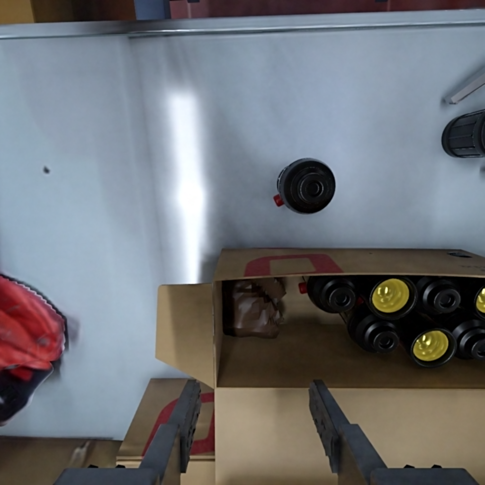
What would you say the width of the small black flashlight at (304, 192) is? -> 3.8 centimeters
